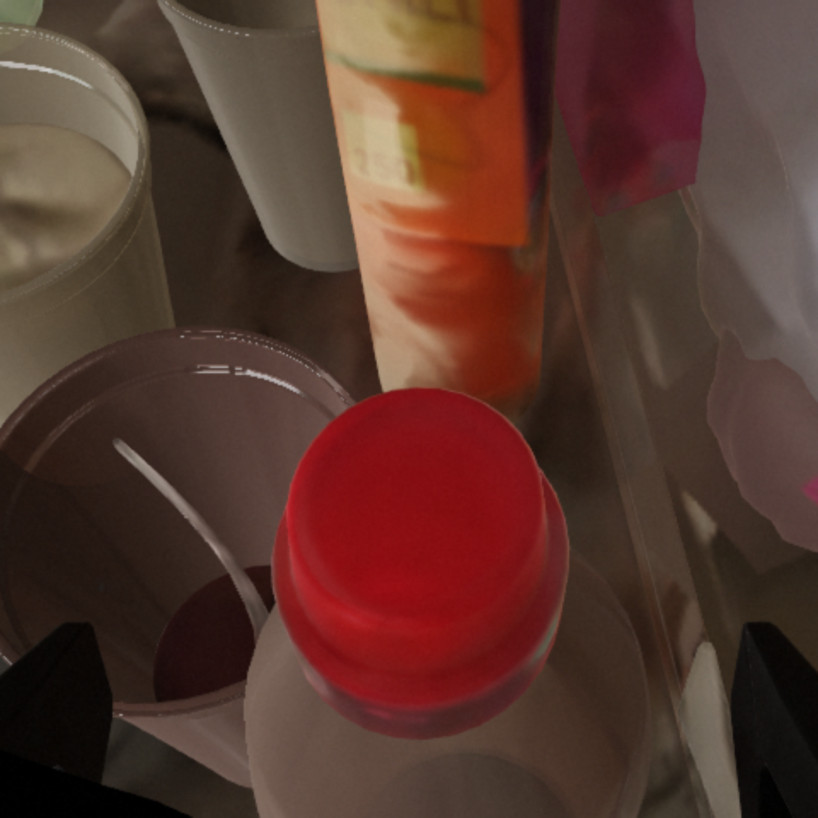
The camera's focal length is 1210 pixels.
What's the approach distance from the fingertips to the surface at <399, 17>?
168mm

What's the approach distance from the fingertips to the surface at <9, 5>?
341mm

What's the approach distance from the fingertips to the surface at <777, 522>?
283mm

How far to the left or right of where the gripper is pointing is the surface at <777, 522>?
125mm right

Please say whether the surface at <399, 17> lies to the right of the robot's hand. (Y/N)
N

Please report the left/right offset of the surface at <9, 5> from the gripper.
165mm left

